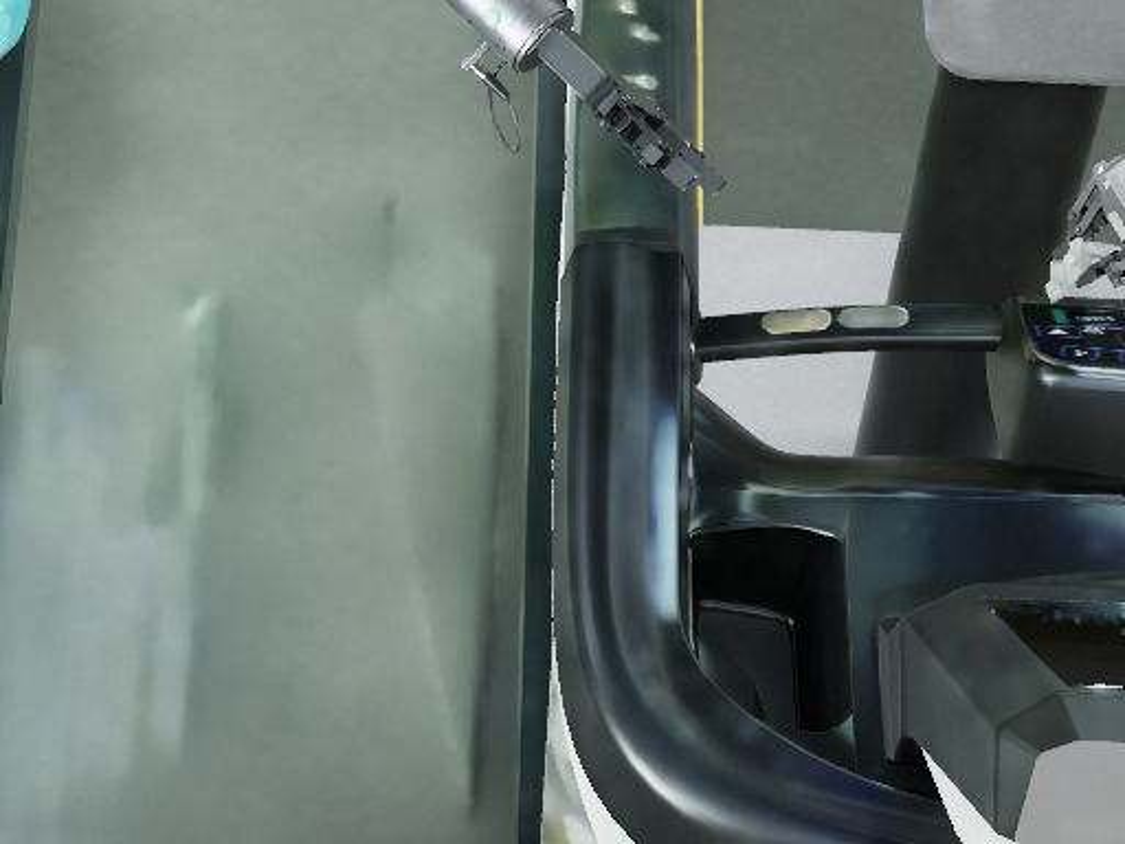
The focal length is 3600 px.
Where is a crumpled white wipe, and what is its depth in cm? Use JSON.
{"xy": [1079, 249], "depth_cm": 239.2}
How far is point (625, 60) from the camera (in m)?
2.633
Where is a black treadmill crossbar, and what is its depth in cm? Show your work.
Pixel: (950, 328)
Edge pixels: (689, 343), (999, 343)
Size in the image = 999 − 689 = 310 px
Real size ≈ 21.9 cm
Distance from the camera = focal length × real size / size in the image = 3600 × 21.9 / 310 = 254.3 cm
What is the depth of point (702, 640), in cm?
248.7
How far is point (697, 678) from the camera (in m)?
2.330
